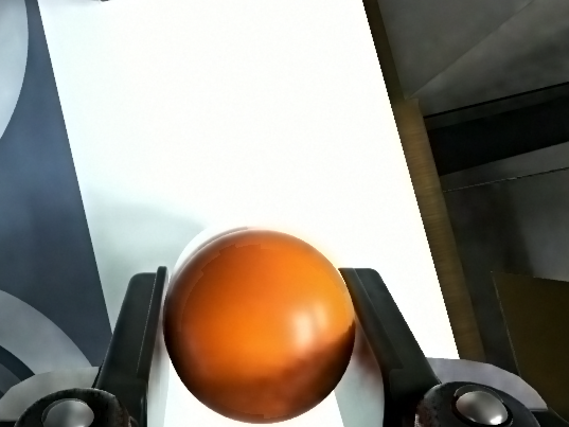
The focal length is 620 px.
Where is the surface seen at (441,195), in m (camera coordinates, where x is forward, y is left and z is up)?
(0.712, -0.171, 0.022)

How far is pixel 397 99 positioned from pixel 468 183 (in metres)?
0.226

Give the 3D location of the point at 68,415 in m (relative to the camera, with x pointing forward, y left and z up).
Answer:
(0.061, 0.022, -0.020)

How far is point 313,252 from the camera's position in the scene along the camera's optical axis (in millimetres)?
89

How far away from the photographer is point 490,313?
3.040 ft

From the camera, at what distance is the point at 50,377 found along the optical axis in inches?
3.11

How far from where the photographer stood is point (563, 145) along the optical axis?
63.9 centimetres

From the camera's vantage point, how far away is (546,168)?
680 millimetres

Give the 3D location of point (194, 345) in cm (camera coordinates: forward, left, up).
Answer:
(8.3, 1.2, -1.8)

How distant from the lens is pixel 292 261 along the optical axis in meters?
0.086

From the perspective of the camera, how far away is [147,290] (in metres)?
0.096

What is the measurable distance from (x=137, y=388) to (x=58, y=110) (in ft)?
0.391

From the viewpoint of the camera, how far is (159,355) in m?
0.089

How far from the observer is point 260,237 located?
0.088m

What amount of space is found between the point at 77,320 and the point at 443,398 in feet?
0.407
